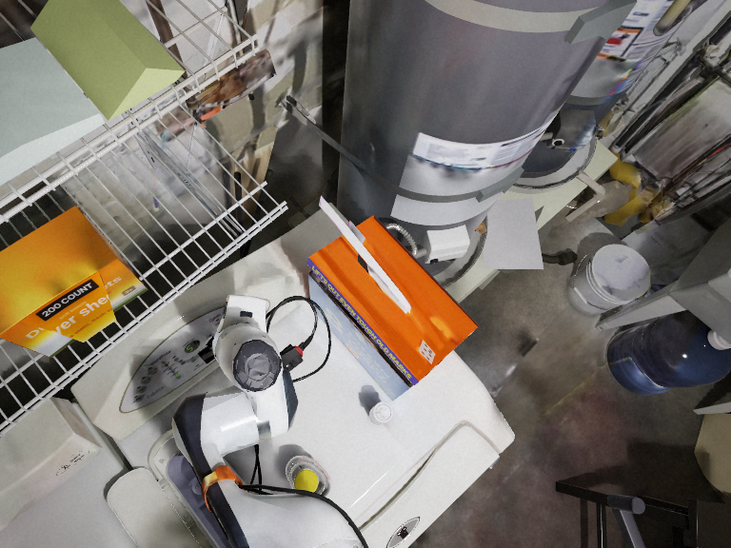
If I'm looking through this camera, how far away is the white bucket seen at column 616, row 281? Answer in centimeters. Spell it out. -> Two hundred twenty-one centimetres
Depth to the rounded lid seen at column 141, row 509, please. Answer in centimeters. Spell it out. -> Ninety-nine centimetres
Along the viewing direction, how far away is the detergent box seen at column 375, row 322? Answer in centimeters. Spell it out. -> Eighty-six centimetres
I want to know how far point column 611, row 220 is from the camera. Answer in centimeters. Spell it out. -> Two hundred twenty-one centimetres
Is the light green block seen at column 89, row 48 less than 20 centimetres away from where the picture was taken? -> No
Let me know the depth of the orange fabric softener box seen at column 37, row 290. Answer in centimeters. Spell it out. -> Sixty-nine centimetres
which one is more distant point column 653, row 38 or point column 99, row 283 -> Point column 653, row 38
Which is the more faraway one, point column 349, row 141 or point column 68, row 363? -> Point column 68, row 363
